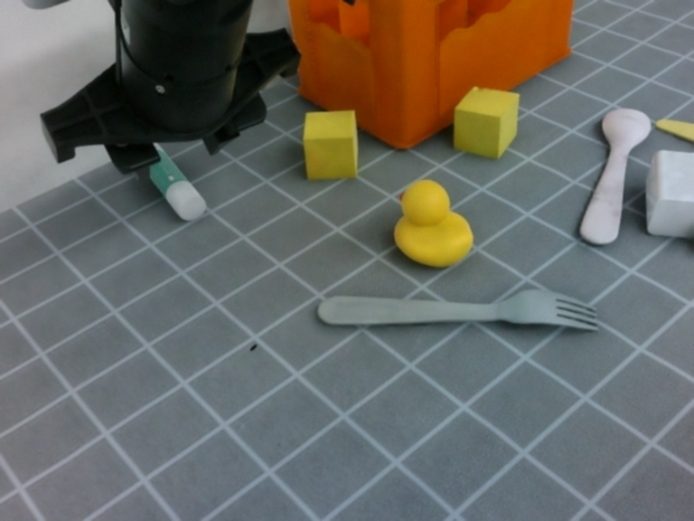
For the log: distance between the yellow cube at (475, 127) and the pink spoon at (635, 123)?
a: 0.113 m
b: 0.224 m
c: 0.159 m
d: 0.080 m
a
In three-dimensional space, how far apart are pixel (4, 480) and pixel (282, 174)?
a: 0.275 m
b: 0.129 m
a
Would you say pixel (610, 17) is behind the grey fork at (515, 312), depth-wise, from the camera's view?
a: Yes
b: No
a
